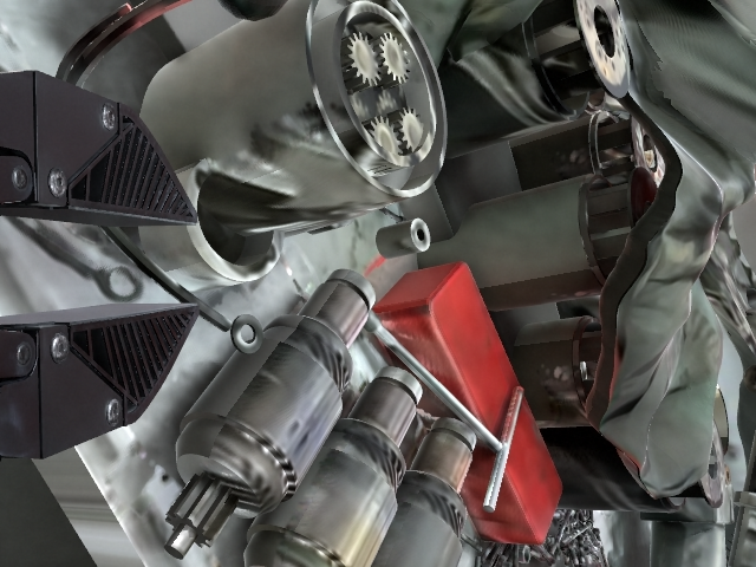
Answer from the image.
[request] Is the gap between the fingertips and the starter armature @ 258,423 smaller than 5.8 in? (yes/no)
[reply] yes
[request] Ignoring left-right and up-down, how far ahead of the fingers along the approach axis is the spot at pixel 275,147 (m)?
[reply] 0.052 m
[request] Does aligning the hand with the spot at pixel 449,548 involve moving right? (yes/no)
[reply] yes
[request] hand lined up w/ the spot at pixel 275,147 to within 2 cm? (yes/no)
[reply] no
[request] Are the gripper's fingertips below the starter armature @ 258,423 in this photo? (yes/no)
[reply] no
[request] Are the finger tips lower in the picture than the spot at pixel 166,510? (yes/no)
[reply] no
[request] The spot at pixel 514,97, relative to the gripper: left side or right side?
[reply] right
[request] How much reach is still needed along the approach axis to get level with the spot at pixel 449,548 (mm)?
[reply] 176 mm
